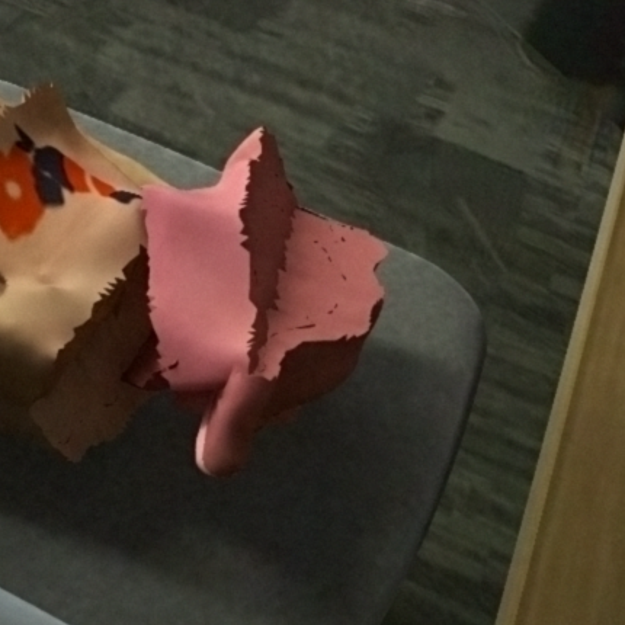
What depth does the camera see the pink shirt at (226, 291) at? 492 mm
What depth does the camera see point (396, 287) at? 713 mm
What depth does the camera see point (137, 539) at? 555 mm
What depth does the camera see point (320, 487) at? 590 mm
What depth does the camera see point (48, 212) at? 504 mm
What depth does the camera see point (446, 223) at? 1577 mm
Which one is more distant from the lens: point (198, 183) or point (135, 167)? point (198, 183)
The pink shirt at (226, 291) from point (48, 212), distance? 101 mm
